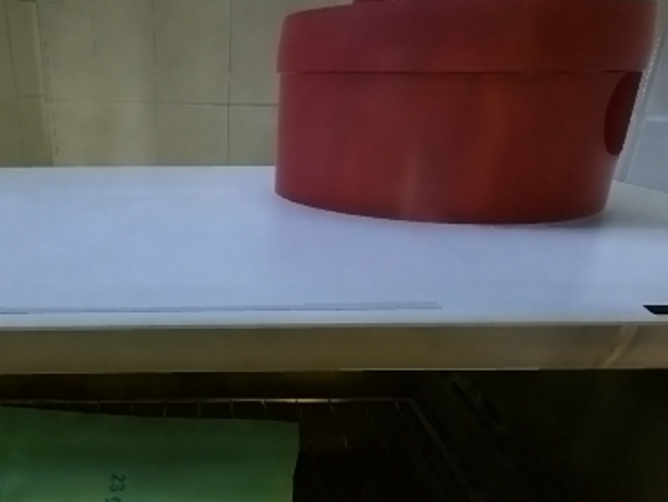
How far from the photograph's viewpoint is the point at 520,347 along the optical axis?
13.0 centimetres

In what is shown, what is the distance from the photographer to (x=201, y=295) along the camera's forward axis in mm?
119

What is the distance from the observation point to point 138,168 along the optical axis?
292mm

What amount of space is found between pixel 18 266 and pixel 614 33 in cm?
17.1

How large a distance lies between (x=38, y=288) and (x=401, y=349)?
0.253 ft

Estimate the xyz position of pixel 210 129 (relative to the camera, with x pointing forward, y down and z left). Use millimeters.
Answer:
(611, -121, 130)

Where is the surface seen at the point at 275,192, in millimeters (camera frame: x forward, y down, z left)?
(240, -22, 25)

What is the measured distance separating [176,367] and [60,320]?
0.025m

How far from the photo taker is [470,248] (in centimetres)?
17.0

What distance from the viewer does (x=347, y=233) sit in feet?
0.585

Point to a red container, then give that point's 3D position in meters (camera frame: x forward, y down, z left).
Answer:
(358, 98), at (0.196, -0.045, -0.004)

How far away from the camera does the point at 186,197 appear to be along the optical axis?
22.2cm

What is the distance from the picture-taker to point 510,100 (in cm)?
19.1

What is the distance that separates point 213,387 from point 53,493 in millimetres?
219

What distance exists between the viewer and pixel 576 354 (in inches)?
5.27
